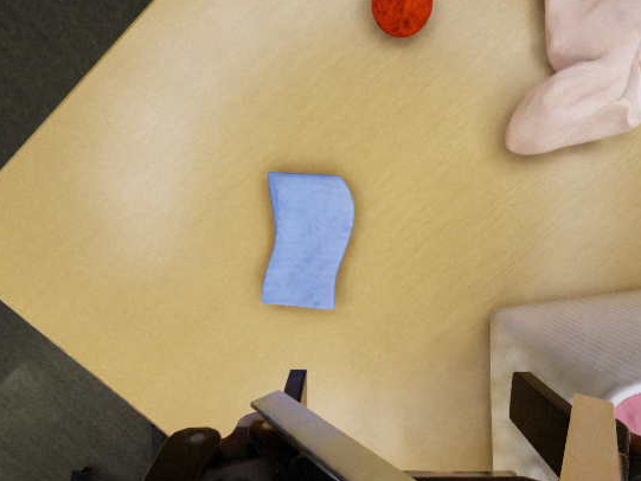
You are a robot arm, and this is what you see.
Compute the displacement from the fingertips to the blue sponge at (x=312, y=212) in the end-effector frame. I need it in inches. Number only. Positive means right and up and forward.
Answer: (-2.0, +2.9, +5.7)
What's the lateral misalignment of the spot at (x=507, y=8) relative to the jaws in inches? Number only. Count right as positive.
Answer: +4.0
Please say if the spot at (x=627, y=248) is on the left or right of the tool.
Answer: right
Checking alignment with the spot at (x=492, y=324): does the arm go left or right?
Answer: right
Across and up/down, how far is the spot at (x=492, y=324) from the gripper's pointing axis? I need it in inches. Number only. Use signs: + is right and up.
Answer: (+4.2, -0.9)
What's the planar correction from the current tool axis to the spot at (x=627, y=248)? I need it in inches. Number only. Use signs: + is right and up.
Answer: (+9.0, +1.7)
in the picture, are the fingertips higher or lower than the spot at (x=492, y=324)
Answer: lower
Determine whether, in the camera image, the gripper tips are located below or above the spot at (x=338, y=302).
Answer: below
